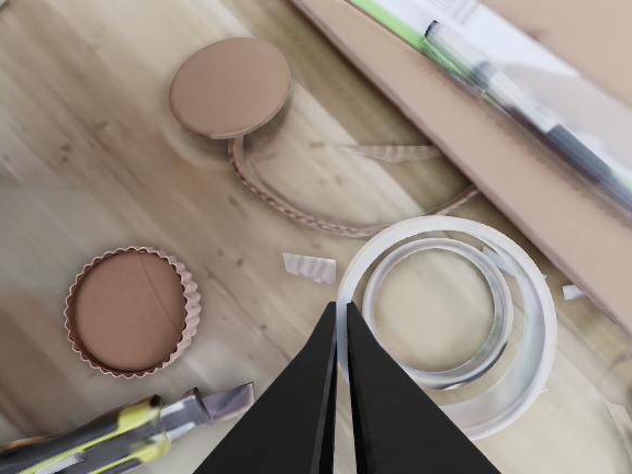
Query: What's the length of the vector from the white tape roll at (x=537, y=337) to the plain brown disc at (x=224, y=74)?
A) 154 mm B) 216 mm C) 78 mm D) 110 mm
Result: B)
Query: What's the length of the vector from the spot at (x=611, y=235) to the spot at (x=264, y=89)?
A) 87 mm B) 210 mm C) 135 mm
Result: B)
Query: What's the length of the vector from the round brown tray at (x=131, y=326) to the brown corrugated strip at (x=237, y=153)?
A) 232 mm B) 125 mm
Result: B)
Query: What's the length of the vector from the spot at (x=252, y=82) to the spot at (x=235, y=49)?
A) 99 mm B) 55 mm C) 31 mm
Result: C)
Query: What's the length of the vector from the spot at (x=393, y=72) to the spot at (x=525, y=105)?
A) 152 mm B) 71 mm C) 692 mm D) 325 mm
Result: B)
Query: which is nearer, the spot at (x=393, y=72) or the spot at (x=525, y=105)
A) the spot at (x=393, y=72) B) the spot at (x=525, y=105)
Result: B)
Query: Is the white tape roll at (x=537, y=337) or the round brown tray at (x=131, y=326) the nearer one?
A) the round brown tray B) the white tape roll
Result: B)
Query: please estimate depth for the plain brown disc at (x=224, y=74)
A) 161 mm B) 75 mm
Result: A)
